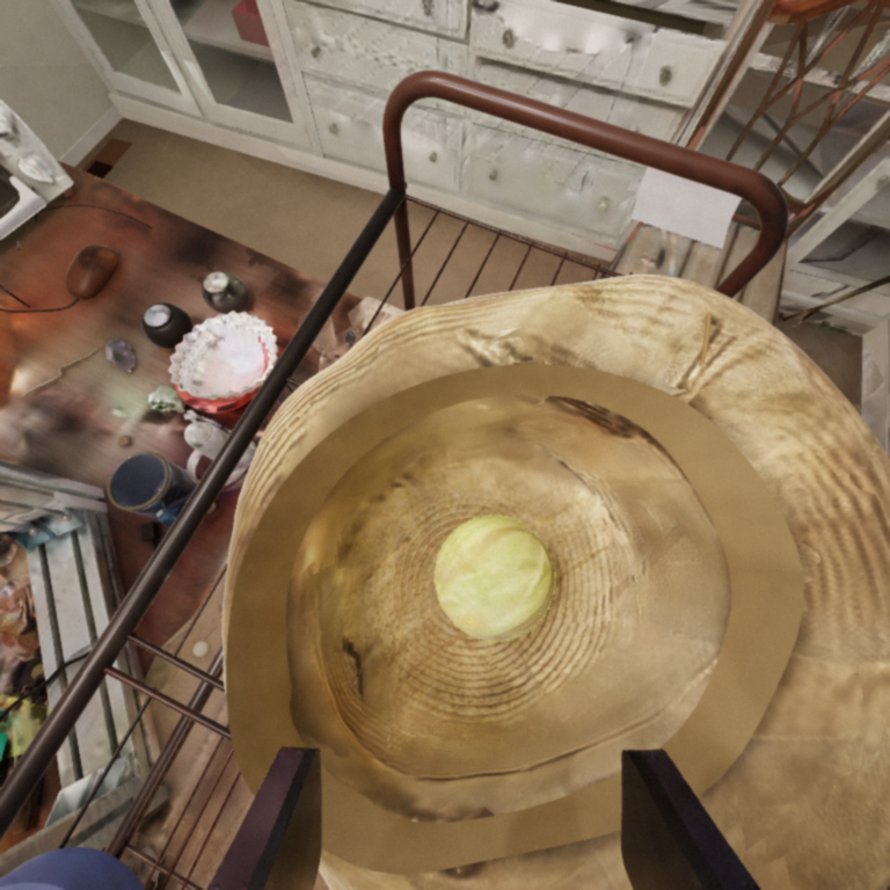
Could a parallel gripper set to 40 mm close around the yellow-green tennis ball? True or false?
false
